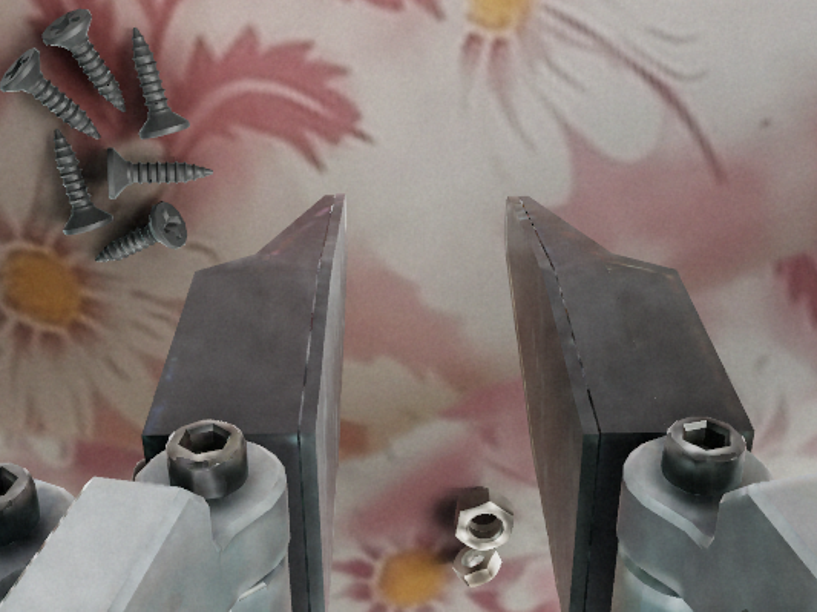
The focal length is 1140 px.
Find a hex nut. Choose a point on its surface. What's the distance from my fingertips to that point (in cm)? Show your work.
Where the fingertips would meet: at (426, 215), depth ≈ 14.0 cm
Hex nut: at (485, 502), depth ≈ 21.1 cm
Forward = object depth − fingertip depth = 21.1 − 14.0 = 7.1 cm
Right of the fingertips ≈ 1.1 cm
Down from the fingertips ≈ 4.7 cm
Straight-line distance = √(forward² + right² + down²) = √(7.1² + 1.1² + 4.7²) = 8.6 cm
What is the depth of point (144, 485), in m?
0.063
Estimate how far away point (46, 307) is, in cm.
19.6
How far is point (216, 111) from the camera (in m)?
0.180
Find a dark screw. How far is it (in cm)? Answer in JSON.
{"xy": [71, 112], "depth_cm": 17.5}
